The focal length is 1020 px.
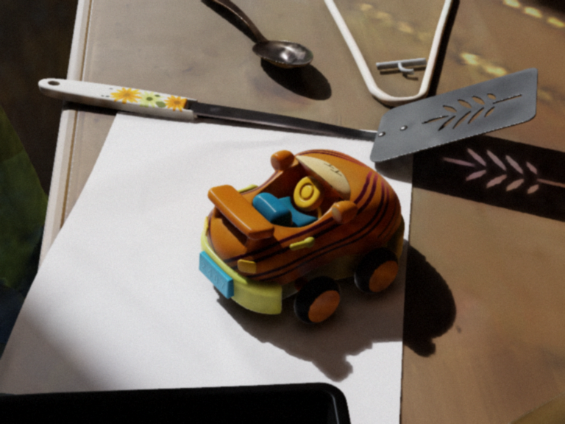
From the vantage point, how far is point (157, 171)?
688mm

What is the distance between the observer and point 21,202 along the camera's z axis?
1.069 meters

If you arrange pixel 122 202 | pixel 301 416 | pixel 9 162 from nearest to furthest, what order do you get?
pixel 301 416, pixel 122 202, pixel 9 162

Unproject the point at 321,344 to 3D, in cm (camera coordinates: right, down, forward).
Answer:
(2.2, 7.3, 56.4)

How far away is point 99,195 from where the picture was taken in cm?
66.6

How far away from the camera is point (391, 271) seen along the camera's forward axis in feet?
1.929

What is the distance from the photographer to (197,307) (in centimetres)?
58.5

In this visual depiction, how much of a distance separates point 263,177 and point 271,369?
174 mm

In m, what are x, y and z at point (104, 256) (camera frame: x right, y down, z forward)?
(-0.107, 0.027, 0.619)

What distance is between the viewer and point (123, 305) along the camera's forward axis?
58.6cm

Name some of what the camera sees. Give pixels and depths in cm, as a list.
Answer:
- spatula (407,121): 71.9 cm
- silver spoon (282,59): 80.6 cm
- white clothes hanger (426,87): 76.7 cm
- orange toy car (244,259): 55.6 cm

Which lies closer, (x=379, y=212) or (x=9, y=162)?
(x=379, y=212)

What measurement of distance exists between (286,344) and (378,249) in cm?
7.6

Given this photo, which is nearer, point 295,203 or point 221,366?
point 221,366

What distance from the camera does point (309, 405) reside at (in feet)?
1.549

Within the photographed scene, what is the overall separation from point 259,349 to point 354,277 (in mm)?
71

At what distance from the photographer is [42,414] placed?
18.32 inches

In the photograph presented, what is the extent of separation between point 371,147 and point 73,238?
0.216 meters
